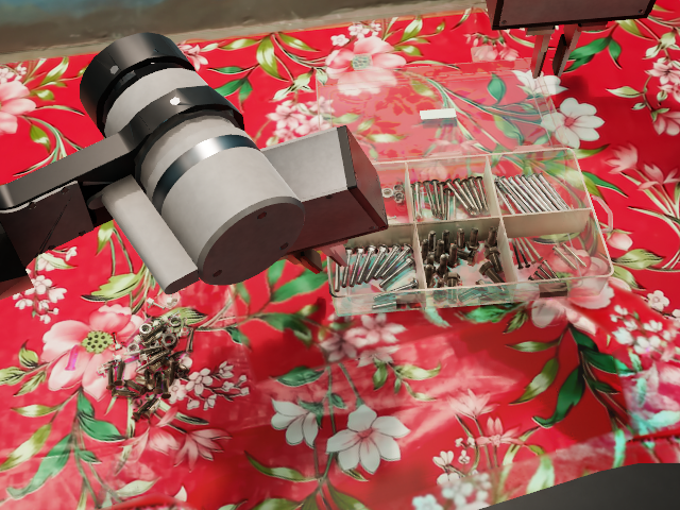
Input: delta depth point column 540, row 71 vs point column 66, row 218, in m? Tell me briefly.
Output: Approximately 0.453 meters.
Input: What's the depth to point column 179, row 90, in m? Answer in a sentence.
Output: It's 0.352 meters away.
Input: What distance separates the clear compartment box located at column 452, row 99 from the camera, in m? Answer in a sentence.
Output: It's roughly 0.836 meters from the lens.
Input: Depth check: is point column 327, row 234 in front of point column 217, row 120 from the camera's point of view?
Output: No
Input: What distance separates point column 125, row 135 from the camera, in m? Answer in a sentence.
Output: I'd say 0.350 meters.
